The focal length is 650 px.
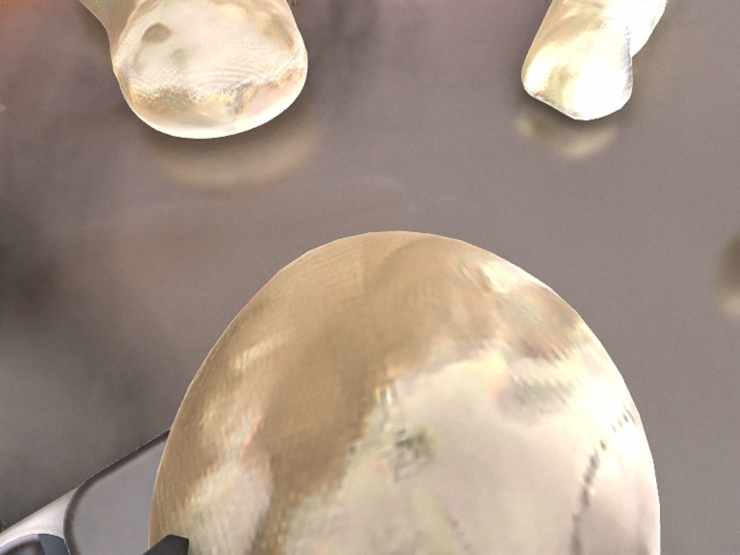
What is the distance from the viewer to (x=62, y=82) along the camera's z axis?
304 mm

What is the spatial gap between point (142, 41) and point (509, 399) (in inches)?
9.22

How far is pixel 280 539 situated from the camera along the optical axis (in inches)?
3.61

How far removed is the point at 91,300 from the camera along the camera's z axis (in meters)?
0.24

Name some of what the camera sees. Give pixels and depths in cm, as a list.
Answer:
- cream dough log (595,63): 27.2 cm

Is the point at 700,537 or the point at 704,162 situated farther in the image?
the point at 704,162

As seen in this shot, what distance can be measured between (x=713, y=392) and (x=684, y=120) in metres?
0.13

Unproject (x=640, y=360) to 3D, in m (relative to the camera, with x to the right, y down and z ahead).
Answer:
(0.094, 0.029, 0.229)

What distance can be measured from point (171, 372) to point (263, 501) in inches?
5.62

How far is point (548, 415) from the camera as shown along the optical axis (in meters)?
0.09

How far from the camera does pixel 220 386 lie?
0.355ft

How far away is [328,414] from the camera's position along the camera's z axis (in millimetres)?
96

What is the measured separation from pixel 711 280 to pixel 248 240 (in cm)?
17.7

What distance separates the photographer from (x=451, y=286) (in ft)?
0.35

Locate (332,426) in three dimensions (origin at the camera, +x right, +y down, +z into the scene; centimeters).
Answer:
(-0.5, 2.2, 9.5)

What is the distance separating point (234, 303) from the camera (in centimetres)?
24.2

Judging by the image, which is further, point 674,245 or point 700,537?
point 674,245

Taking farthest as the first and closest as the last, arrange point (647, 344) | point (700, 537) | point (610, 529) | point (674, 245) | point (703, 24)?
point (703, 24), point (674, 245), point (647, 344), point (700, 537), point (610, 529)
